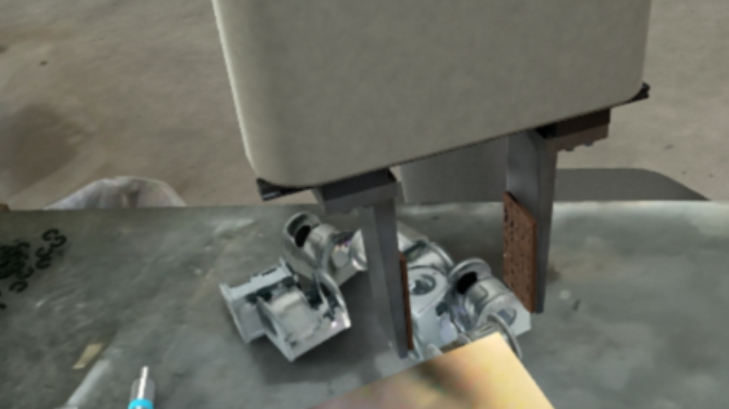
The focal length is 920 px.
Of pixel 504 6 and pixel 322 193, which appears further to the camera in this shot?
pixel 322 193

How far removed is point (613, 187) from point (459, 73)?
0.96 metres

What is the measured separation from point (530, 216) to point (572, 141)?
0.04 metres

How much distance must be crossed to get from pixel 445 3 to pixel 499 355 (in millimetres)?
140

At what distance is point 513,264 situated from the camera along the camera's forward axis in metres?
0.39

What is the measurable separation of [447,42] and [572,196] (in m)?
0.95

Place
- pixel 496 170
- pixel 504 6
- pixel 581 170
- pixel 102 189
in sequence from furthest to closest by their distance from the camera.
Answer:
pixel 102 189, pixel 581 170, pixel 496 170, pixel 504 6

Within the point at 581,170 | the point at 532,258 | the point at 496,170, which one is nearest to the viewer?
the point at 532,258

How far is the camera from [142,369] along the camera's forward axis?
470 mm

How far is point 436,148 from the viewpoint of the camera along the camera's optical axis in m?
0.31

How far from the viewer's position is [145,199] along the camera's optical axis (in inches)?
65.87

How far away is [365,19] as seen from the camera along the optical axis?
0.28 metres

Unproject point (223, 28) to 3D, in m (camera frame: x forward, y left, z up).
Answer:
(0.283, 0.043, 0.054)

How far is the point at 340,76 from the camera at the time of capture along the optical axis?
283mm

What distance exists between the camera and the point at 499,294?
0.43 m

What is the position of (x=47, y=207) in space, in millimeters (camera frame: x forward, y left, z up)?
(1663, 564, -6)

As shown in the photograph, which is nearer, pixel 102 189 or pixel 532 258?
pixel 532 258

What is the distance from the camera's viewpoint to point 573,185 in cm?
122.9

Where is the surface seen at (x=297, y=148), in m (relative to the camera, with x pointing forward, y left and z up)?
(0.293, 0.021, 0.018)

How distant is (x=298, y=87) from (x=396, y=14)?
37 millimetres

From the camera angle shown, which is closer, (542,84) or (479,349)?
(479,349)

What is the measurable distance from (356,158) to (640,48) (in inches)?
4.31

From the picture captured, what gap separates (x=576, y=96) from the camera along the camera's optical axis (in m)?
0.32
